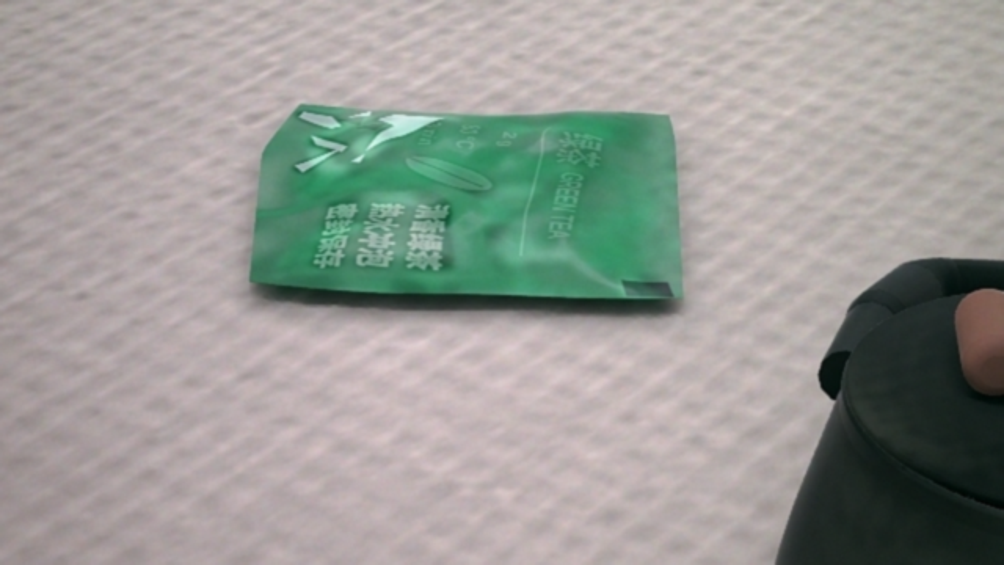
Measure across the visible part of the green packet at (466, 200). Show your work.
Actual size ≈ 9.5 cm
Edge pixels: (257, 196), (679, 206)
Size in pixels = √((679 - 257)² + (206 - 196)²) = 422 px
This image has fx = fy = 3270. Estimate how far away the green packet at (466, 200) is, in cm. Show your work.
Distance = focal length · actual size / size in pixels = 3270 · 9.5 / 422 = 73.6 cm
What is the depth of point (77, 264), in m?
0.714
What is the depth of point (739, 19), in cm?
84.2
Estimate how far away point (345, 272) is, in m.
0.702
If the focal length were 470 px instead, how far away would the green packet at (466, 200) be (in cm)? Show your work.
Distance = focal length · actual size / size in pixels = 470 · 9.5 / 422 = 10.6 cm
